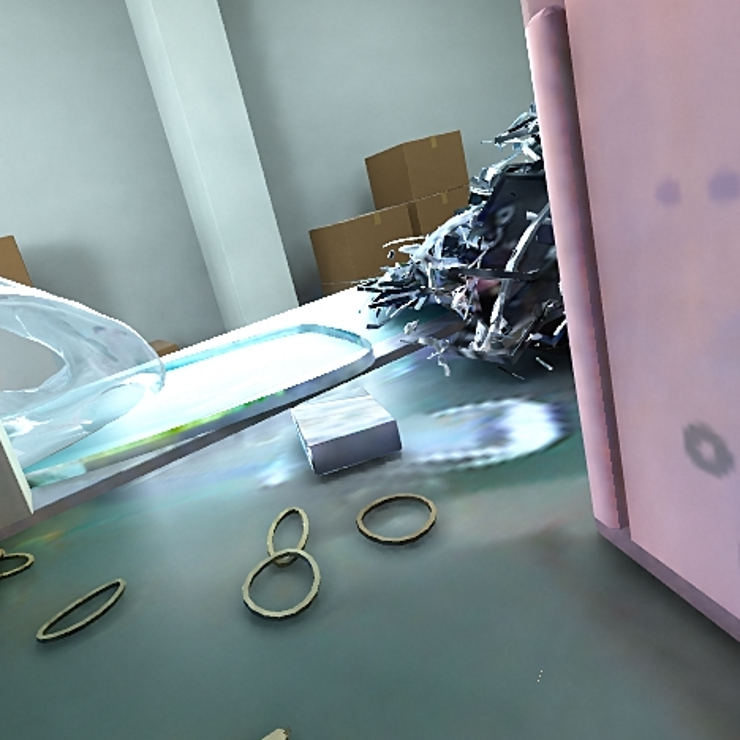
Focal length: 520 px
**Question:** Please tell me the depth of the rubber bands at x=29, y=557 as seen from the camera. I need it in cm. Round it. Format: JSON
**Answer:** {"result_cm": 23}

**Question:** Please compute the straight-line distance between the rubber bands at x=29, y=557 and pixel x=677, y=331. I need it in cm. Round it. Format: JSON
**Answer:** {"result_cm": 28}

**Question:** Camera-wise, pixel x=57, y=476 or pixel x=304, y=331, which is closer? Format: JSON
**Answer:** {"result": "pixel x=57, y=476"}

**Question:** Is pixel x=675, y=5 nearer the camera than pixel x=555, y=288, or is it the reverse? Format: JSON
**Answer:** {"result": "pixel x=675, y=5"}

**Question:** Depth-wise, which is further back, pixel x=544, y=78 or pixel x=209, y=421? Format: JSON
**Answer:** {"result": "pixel x=209, y=421"}

**Question:** depth from camera for pixel x=677, y=331
I need it in cm. Round it. Format: JSON
**Answer:** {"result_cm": 13}

